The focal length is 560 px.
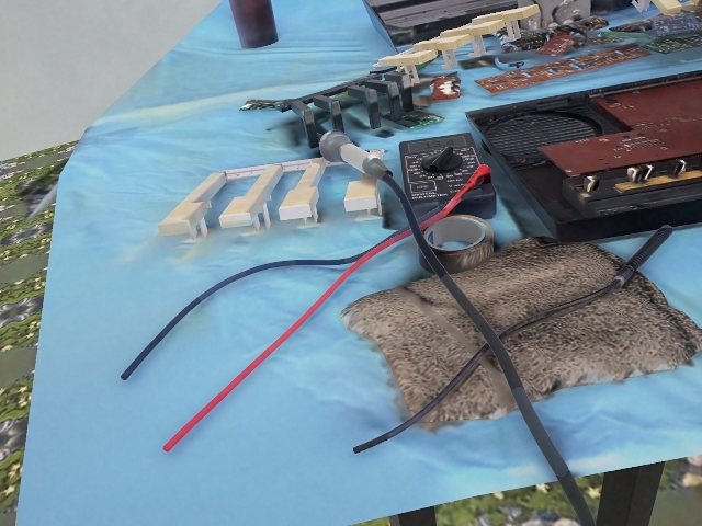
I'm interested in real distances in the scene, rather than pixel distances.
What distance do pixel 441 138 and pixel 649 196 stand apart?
176mm

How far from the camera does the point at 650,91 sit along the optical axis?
1.747 ft

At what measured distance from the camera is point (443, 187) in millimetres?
408

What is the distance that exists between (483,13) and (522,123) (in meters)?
0.312

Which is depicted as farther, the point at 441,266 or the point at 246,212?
the point at 246,212

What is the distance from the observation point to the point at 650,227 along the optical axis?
35.9cm

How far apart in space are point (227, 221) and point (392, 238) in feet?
0.378

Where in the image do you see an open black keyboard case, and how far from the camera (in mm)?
(641, 141), 412 mm

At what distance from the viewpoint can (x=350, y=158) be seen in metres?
0.448

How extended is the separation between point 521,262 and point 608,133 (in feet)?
0.697

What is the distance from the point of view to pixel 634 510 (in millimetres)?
536

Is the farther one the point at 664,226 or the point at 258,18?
the point at 258,18

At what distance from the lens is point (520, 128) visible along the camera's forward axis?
0.519m

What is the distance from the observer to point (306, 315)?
337 mm

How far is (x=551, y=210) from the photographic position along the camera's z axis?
39.7 cm

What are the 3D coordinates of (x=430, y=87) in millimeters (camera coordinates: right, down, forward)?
(92, -203, 646)

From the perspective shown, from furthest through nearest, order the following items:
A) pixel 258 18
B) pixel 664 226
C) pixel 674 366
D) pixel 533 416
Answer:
pixel 258 18 > pixel 664 226 > pixel 674 366 > pixel 533 416

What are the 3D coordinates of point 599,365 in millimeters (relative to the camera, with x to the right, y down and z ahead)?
(120, 49, 270)
